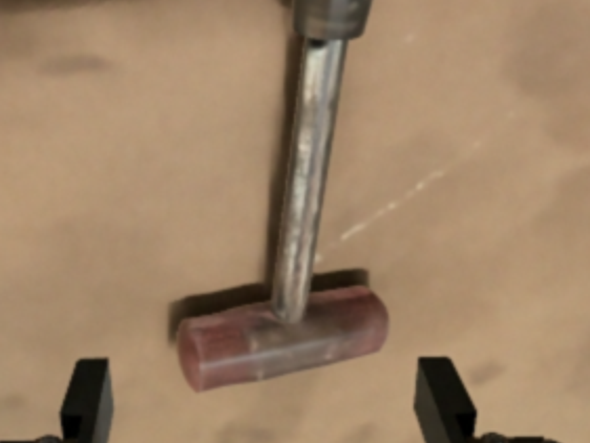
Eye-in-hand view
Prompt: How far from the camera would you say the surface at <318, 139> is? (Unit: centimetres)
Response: 28.5 cm or so.

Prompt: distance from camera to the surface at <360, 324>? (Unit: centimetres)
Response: Looks like 34.2 cm.

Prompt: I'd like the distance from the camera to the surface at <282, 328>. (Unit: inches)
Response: Depth: 13.0 in.

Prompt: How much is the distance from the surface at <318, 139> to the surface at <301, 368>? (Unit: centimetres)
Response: That's roughly 10.7 cm.

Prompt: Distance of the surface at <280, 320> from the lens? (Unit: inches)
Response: 13.0 in.

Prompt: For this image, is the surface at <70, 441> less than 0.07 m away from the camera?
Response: No

